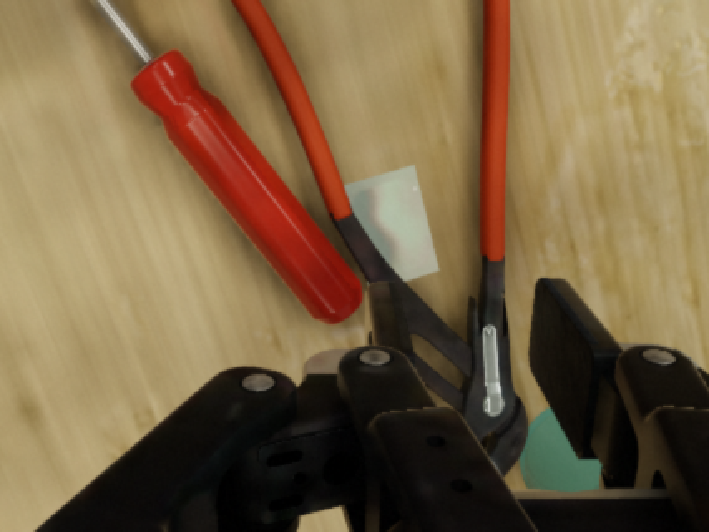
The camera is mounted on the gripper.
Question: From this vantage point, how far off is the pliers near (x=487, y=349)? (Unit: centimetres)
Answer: roughly 33.8 centimetres

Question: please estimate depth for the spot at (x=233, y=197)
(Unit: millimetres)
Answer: roughly 292 millimetres

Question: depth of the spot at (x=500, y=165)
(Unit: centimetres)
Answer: roughly 32.1 centimetres

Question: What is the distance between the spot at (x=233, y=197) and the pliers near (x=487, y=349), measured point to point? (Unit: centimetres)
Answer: roughly 13.0 centimetres

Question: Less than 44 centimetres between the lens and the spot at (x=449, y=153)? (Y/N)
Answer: Y

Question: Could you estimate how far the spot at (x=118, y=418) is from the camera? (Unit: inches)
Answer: roughly 12.8 inches

